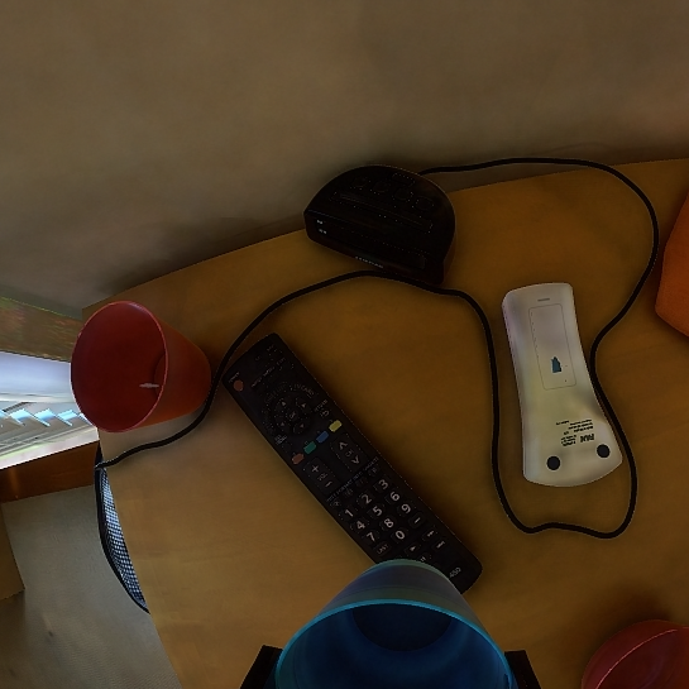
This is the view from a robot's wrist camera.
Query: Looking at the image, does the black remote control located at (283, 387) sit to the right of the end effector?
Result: no
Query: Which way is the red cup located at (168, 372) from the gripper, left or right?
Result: left
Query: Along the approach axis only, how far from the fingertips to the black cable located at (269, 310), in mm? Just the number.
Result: 166
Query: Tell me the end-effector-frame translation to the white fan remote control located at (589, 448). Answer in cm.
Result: right: 11.5, then up: 5.2, then forward: 12.3
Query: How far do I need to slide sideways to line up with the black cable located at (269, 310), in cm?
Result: left: 9.3
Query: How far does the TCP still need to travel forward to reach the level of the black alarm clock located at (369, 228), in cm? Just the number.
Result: 13.8
